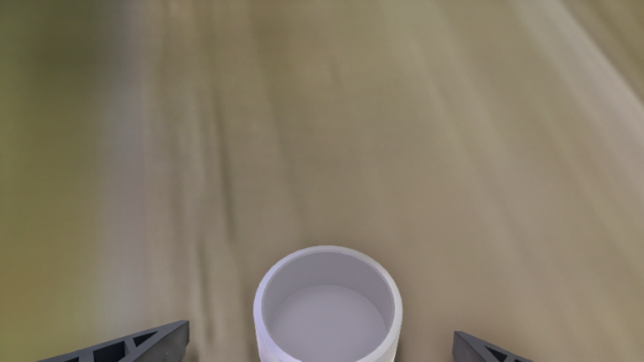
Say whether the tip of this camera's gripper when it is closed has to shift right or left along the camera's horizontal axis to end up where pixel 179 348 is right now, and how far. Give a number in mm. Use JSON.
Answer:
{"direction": "left", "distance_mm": 25}

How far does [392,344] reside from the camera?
0.112 m

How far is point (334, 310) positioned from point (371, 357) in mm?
21

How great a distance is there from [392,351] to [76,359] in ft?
0.175

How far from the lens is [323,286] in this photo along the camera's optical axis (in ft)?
0.435

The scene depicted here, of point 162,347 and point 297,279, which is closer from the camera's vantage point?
point 162,347

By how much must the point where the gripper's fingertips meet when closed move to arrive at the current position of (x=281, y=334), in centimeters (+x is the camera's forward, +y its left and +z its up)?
(0.7, 0.8, -0.1)

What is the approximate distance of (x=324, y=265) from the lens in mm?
128

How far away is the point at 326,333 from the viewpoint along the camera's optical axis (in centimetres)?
12.5

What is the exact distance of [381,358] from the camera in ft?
0.361

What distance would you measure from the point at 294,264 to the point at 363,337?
0.020 meters

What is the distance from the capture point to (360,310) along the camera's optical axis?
0.423 feet

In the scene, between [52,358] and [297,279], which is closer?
[52,358]

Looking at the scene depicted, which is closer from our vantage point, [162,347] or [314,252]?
[162,347]

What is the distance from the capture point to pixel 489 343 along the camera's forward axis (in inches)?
4.30

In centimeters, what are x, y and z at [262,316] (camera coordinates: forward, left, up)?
(11.4, 1.1, -2.5)

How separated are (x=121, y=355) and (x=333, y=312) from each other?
0.145ft

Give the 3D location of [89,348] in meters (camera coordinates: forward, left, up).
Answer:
(0.096, 0.035, -0.025)

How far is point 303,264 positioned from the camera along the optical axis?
0.125m

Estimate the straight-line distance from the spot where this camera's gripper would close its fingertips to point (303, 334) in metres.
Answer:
0.008

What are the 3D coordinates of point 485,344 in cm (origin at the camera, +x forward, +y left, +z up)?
(10.8, -2.8, -2.8)

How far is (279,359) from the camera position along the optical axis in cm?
10.9
